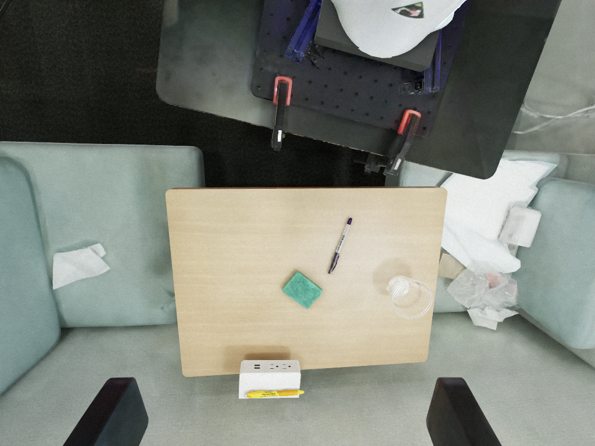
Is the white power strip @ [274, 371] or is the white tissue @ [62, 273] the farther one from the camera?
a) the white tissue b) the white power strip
a
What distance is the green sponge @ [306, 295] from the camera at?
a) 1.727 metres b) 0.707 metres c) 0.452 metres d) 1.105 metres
b
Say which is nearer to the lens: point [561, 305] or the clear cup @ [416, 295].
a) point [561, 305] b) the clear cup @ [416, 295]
b
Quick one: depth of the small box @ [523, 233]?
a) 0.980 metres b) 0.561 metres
a
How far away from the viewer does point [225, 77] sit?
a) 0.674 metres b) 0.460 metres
b
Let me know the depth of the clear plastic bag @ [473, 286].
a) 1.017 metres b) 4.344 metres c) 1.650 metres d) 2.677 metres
a
